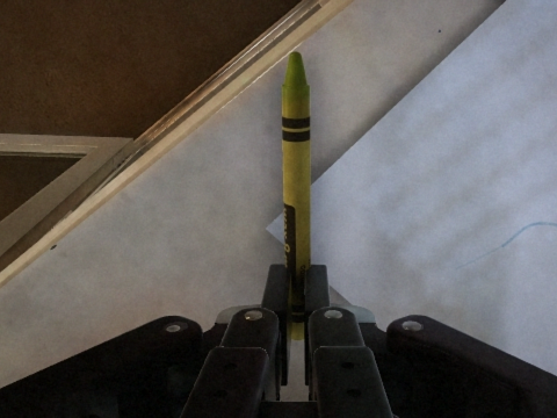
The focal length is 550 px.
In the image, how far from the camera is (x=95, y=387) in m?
0.111

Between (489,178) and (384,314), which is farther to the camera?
(384,314)

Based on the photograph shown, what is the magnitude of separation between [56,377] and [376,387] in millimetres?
62

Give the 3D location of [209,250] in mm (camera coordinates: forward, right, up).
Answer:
(204, -25, -15)

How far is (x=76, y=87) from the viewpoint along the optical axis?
4.199 feet

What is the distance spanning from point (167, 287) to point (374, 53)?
0.373 ft

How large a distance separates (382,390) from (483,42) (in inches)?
4.81

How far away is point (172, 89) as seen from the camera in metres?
1.270

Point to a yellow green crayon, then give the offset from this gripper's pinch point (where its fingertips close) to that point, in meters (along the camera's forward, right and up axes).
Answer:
(299, 93), offset (-0.031, -0.001, 0.059)

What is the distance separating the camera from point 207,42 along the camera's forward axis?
1225 mm

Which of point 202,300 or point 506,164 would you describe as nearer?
point 506,164

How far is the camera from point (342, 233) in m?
0.197

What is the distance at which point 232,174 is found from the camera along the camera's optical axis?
192mm

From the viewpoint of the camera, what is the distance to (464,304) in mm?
206

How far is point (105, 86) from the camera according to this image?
4.184 feet

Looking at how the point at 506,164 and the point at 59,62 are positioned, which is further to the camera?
the point at 59,62

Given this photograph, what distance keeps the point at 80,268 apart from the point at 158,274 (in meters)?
0.029

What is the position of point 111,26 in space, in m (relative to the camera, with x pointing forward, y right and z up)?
(1.223, -0.364, 0.401)
